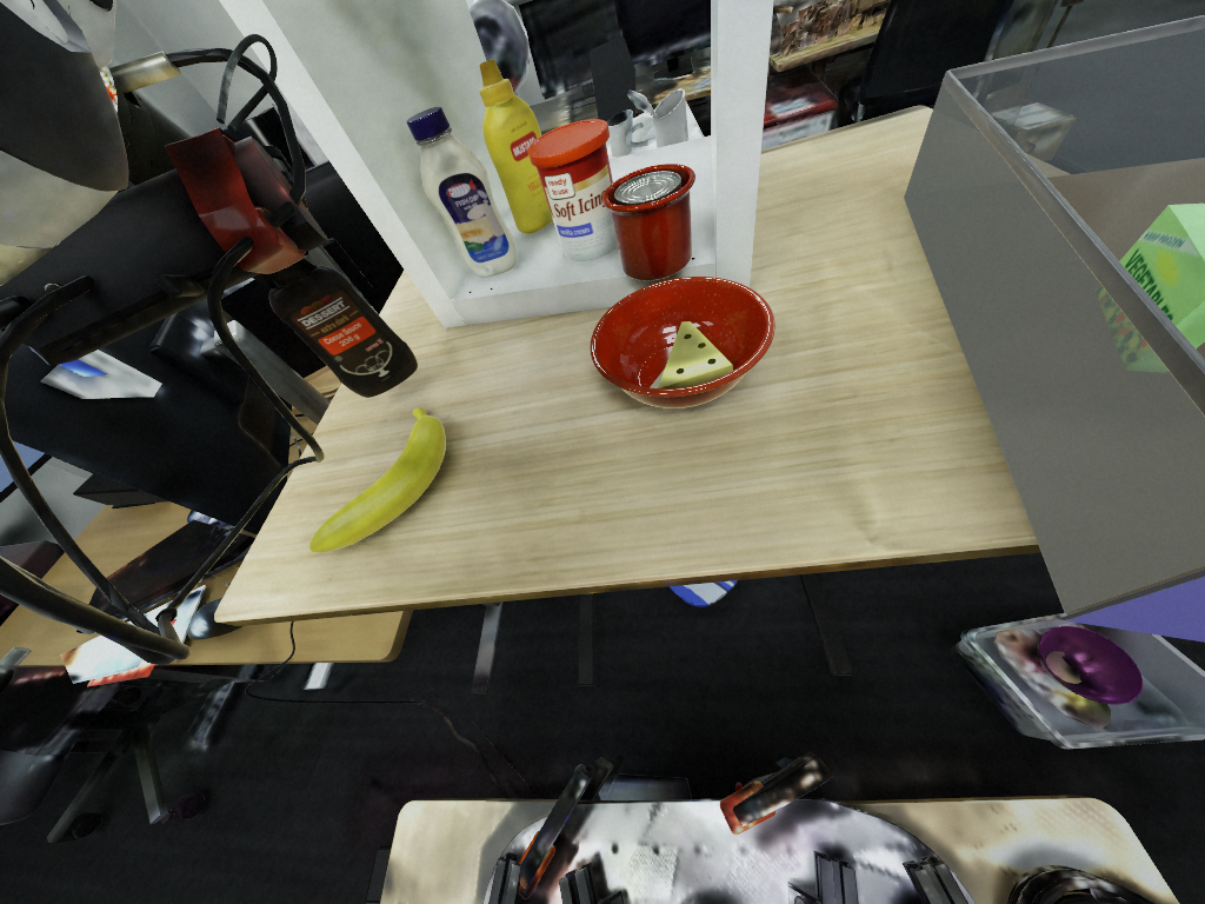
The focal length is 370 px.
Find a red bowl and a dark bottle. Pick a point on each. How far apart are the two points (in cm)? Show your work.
Red bowl: at (744, 334), depth ≈ 35.0 cm
Dark bottle: at (338, 344), depth ≈ 38.0 cm
Offset in the image plane ≈ 40.3 cm
Depth offset = 38.0 - 35.0 = 3.0 cm
Straight-line distance = √(offset in the image plane² + depth offset²) = √(40.3² + 3.0²) = 40.4 cm
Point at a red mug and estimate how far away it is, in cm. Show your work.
Position in the image: (658, 231)
Opposite edges: (643, 168), (674, 273)
Apparent span = √((674 - 643)² + (273 - 168)²) = 109 px
True span ≈ 11.3 cm
Distance from the camera = focal length · true span / apparent span = 370 · 11.3 / 109 = 38.4 cm
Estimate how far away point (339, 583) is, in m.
0.324
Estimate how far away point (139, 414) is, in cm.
45.7
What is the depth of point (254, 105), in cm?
18.1
